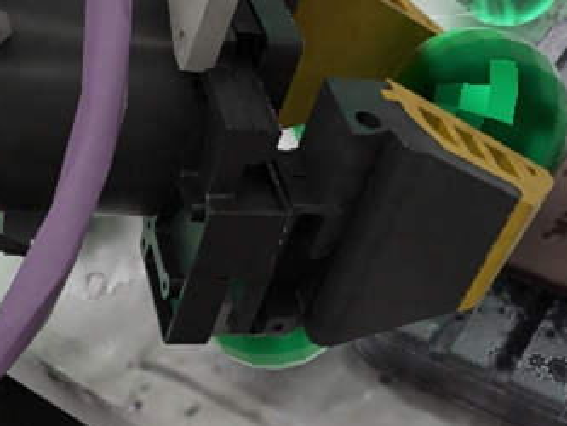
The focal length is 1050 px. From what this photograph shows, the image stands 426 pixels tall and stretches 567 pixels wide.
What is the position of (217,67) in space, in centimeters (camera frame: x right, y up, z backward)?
(-1.4, 3.0, -21.7)

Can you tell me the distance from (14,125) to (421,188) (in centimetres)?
8.5

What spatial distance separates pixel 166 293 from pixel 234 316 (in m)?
0.02

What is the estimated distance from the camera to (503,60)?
26.5 cm

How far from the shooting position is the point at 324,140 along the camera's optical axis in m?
0.22

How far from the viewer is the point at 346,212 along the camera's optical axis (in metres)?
0.23

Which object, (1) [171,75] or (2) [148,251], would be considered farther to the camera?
(2) [148,251]

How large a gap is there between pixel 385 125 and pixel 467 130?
35 millimetres

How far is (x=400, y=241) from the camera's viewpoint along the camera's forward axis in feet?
0.75

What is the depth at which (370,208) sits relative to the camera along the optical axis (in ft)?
0.74

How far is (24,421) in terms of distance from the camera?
2.280 feet

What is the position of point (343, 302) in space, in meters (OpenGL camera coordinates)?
(0.013, -0.020, -0.239)

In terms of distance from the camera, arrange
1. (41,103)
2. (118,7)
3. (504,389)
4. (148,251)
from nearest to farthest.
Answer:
(118,7) < (41,103) < (148,251) < (504,389)

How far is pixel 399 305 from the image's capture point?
0.805 ft

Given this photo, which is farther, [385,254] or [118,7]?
[385,254]

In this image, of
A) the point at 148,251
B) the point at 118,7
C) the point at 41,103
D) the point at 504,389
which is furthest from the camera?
the point at 504,389

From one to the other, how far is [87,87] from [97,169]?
0.01 m

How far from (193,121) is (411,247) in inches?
2.18

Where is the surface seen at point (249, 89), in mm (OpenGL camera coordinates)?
(-7, 25, -215)

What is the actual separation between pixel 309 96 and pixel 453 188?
0.09 meters

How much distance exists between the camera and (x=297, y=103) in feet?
0.98

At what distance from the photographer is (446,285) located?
0.807 ft
